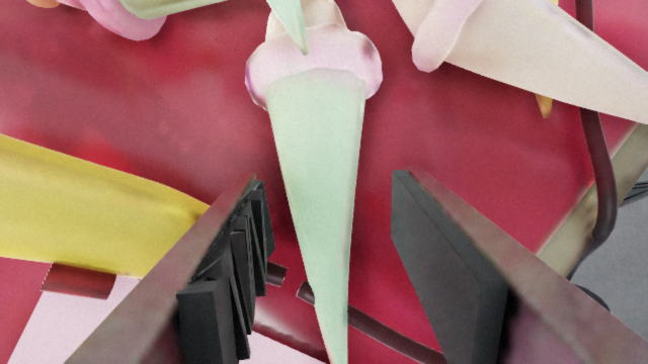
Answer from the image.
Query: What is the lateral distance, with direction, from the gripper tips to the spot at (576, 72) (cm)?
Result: Right 6.5 cm
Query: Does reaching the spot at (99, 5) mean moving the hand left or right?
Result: Left
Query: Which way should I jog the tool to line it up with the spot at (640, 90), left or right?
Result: Right
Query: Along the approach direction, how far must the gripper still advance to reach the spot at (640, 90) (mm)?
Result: Around 8 mm
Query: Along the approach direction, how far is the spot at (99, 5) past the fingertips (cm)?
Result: Around 2.0 cm
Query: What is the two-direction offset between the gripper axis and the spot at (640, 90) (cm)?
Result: Right 8.1 cm, then up 2.9 cm
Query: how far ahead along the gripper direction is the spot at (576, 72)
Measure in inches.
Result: Around 0.4 in
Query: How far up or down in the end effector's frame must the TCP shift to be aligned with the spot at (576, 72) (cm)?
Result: Up 3.3 cm
